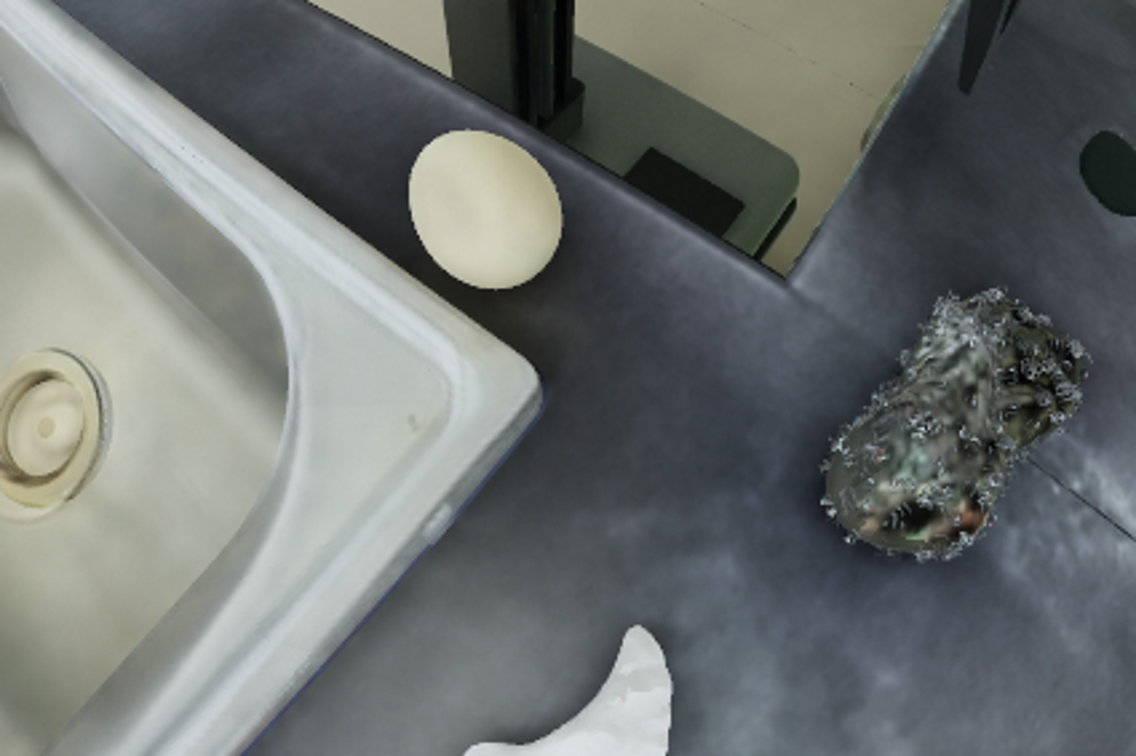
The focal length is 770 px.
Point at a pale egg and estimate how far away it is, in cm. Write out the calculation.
Pixel: (490, 182)
Edges: (485, 134), (485, 288)
Size in pixels = 288 − 134 = 154 px
True size ≈ 4.6 cm
Distance from the camera = focal length × true size / size in pixels = 770 × 4.6 / 154 = 23.0 cm
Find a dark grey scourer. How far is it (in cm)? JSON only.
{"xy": [984, 386], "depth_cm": 20.0}
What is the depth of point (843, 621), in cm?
19.3
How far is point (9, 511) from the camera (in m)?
0.363
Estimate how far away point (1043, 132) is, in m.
0.283
